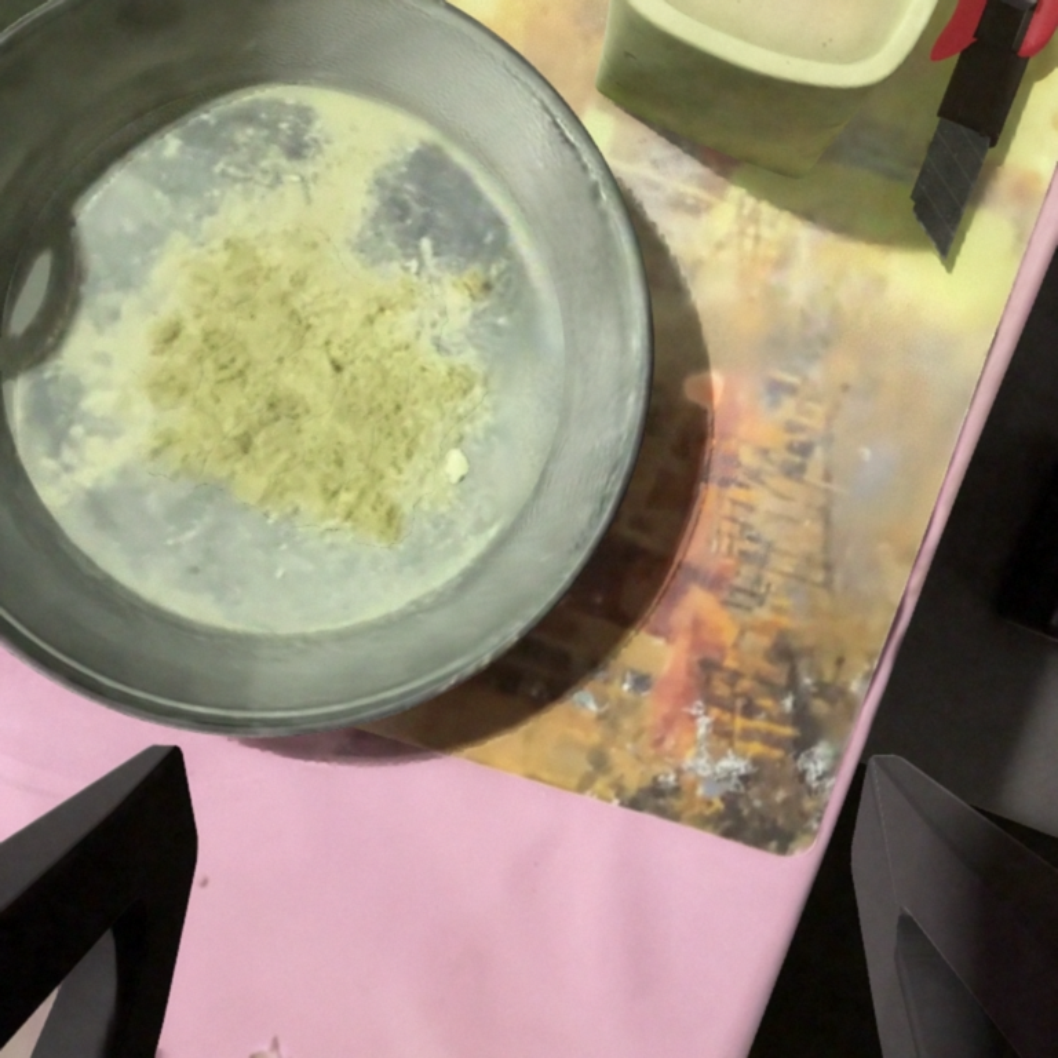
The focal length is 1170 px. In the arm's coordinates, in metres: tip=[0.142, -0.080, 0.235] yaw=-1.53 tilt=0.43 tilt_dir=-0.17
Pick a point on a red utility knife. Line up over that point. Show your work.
Red utility knife: at (992, 40)
Going straight down, the gripper lands at: (458, 523)
Offset right in the image ≈ 0.178 m
Offset up in the image ≈ 0.166 m
Image right, in the arm's axes = (cos(yaw), sin(yaw)) = (cos(-1.53), sin(-1.53)) = (0.041, -0.999)
Image up, in the arm's axes = (-sin(yaw), cos(yaw)) = (0.999, 0.041)
Move = offset right × image right + offset up × image up = 0.178 × (0.041, -0.999) + 0.166 × (0.999, 0.041) = (0.173, -0.171) m
Goal = tip + move = (0.142, -0.080) + (0.173, -0.171) = (0.315, -0.251) m
Distance to move = √(0.173² + (-0.171)²) = 0.243 m
Lined up before the move (within 0.02 m)? 0.243 ≥ 0.02, so no
